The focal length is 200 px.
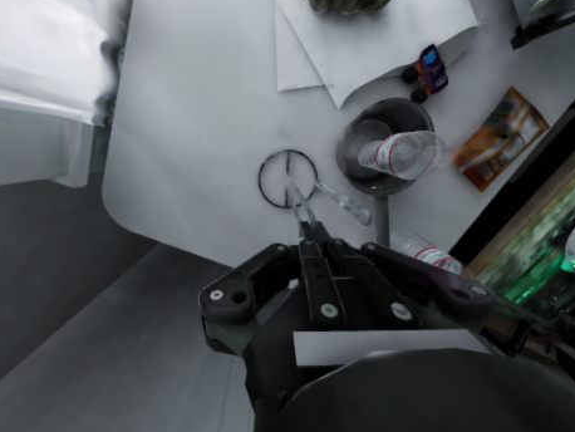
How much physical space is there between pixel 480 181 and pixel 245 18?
0.544m

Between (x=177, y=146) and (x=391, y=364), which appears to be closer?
(x=391, y=364)

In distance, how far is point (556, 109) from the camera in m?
0.419

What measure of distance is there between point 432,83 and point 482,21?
0.140 m

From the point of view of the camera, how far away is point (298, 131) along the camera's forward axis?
38.6 cm

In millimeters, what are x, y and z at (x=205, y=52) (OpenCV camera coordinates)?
(-147, -284, 328)

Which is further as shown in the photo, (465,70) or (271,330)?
(465,70)

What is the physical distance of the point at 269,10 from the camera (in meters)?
0.319

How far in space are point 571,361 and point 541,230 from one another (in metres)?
0.455

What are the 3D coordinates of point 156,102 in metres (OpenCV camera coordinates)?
(-0.248, -0.210, 0.345)

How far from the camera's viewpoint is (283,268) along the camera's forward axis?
0.113 m

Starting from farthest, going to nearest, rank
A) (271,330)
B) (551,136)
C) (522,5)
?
(551,136), (522,5), (271,330)

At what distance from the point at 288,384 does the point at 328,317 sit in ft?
0.074

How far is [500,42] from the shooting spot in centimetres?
36.9

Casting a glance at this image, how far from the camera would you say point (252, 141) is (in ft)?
1.260

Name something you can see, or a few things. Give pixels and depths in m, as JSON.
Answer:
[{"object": "toy monster truck", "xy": [429, 54], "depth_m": 0.326}, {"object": "metal wire stand", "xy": [368, 221], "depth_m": 0.201}, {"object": "orange snack bag", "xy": [514, 119], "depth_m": 0.385}]

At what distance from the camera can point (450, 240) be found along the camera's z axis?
19.80 inches

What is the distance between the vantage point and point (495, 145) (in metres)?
0.391
